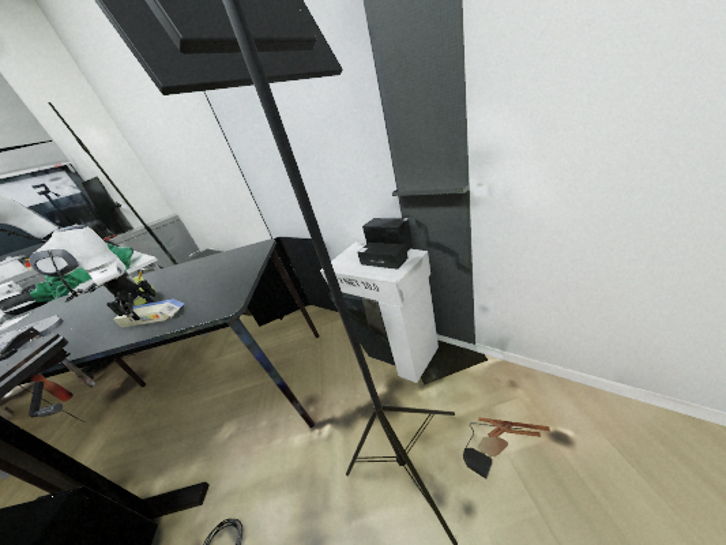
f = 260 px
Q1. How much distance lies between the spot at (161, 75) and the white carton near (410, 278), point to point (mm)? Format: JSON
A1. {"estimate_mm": 926}

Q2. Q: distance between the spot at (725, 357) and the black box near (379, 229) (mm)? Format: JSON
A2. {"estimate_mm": 1239}

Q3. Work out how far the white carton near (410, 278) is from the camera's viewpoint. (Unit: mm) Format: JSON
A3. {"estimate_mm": 1087}

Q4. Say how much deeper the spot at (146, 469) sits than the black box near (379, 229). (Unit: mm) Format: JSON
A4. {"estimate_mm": 178}

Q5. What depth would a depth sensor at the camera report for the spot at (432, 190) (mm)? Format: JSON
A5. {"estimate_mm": 1000}

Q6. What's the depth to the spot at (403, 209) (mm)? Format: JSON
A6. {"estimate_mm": 1176}

